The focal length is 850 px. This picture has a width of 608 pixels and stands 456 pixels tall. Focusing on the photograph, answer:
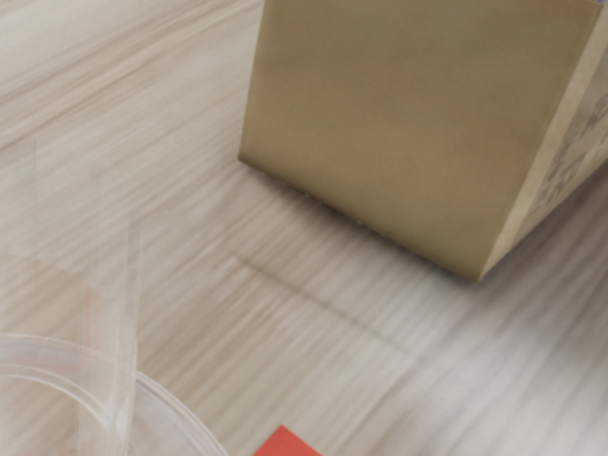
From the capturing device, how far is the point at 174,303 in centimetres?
27.0

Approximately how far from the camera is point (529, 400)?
27.1 cm

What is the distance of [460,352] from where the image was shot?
0.916 feet

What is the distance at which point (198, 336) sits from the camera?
0.26 m

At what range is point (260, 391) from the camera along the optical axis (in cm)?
25.1

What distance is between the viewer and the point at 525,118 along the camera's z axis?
0.27 metres

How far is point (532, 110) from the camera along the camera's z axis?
26.2cm

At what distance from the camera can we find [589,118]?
0.30 metres

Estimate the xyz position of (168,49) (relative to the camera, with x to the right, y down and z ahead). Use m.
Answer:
(-0.062, -0.083, 0.393)

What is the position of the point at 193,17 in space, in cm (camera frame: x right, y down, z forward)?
(-5.4, -10.5, 42.2)

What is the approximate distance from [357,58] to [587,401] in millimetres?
117

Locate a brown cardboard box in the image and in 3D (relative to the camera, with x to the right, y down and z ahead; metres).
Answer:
(366, 5), at (0.017, -0.068, 0.273)
